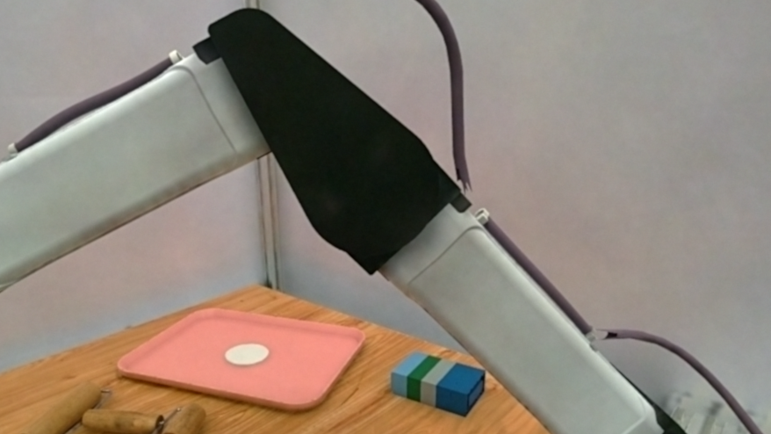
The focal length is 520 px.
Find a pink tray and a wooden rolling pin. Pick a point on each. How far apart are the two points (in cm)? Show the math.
Pink tray: at (191, 357), depth ~ 75.5 cm
Wooden rolling pin: at (79, 405), depth ~ 60.9 cm
Gap across the image ~ 9.4 cm
Depth gap = 75.5 - 60.9 = 14.6 cm
Straight-line distance = sqrt(gap across the image**2 + depth gap**2) = sqrt(9.4**2 + 14.6**2) = 17.4 cm
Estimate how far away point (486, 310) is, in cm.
28.1
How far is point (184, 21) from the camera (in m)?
0.867
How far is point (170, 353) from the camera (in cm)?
76.7
